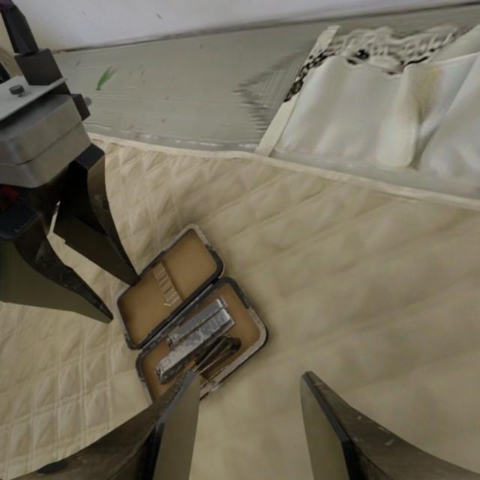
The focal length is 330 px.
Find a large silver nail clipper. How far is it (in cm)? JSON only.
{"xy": [196, 343], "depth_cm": 23.4}
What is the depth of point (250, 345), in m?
0.222
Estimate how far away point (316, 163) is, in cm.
26.5
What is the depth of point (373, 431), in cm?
8.0
